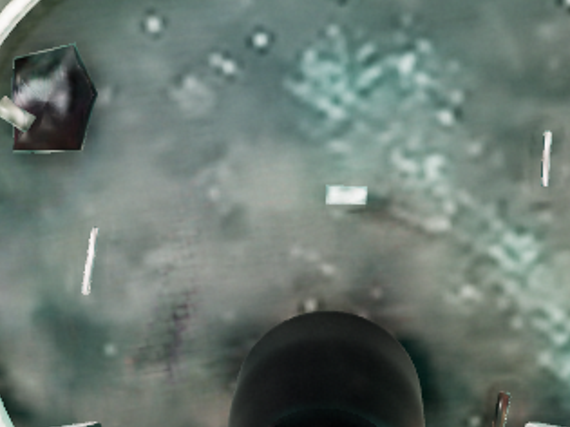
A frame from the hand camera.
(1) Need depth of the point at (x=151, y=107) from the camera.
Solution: 9.8 in
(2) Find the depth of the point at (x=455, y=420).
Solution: 10.2 in
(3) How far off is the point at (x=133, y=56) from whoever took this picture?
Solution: 9.7 in
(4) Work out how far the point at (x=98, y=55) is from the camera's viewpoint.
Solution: 9.7 in
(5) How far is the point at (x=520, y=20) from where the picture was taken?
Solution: 9.4 in
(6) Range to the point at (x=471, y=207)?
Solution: 9.8 in
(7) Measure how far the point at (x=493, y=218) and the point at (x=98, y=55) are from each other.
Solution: 3.5 in
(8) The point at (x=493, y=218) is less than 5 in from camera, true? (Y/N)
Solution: N
